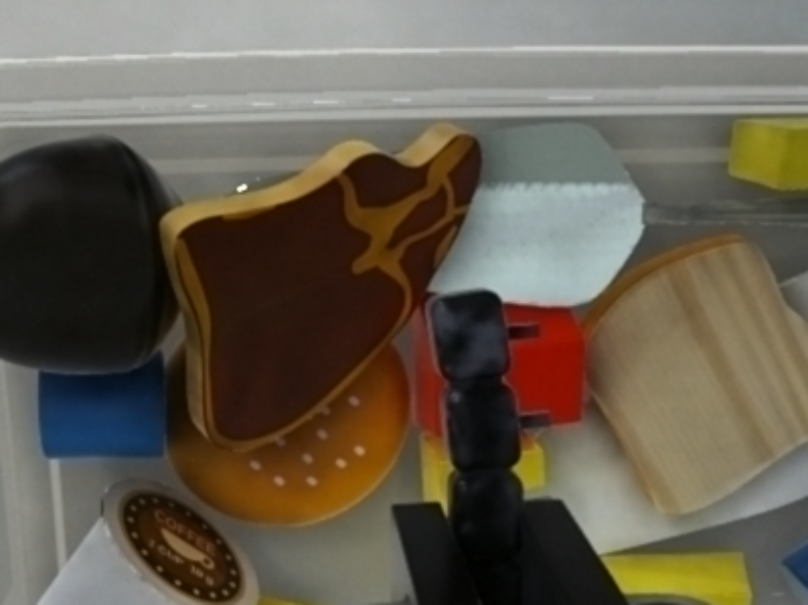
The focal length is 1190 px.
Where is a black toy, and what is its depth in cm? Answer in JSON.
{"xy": [75, 247], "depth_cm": 25.1}
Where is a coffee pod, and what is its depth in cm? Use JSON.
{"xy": [148, 567], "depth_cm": 29.3}
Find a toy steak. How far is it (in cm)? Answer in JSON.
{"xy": [308, 314], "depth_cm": 28.2}
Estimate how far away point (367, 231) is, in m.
0.279
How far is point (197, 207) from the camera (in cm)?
25.8
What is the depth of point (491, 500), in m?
0.161
